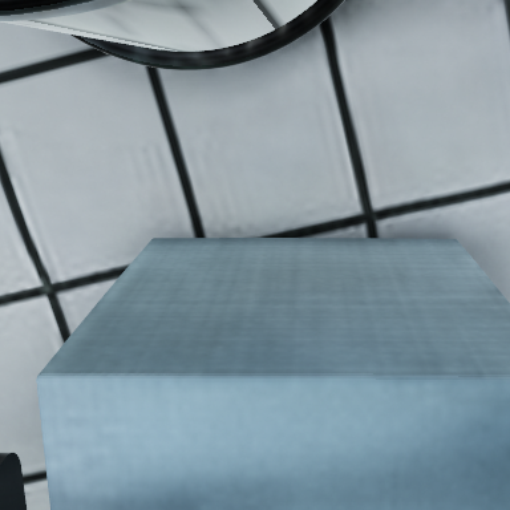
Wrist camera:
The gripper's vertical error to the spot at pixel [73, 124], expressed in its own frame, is 5.7 centimeters up.
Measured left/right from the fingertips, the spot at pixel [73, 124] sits 4.6 centimeters to the left.
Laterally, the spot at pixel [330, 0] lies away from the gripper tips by 1.0 centimeters to the right.
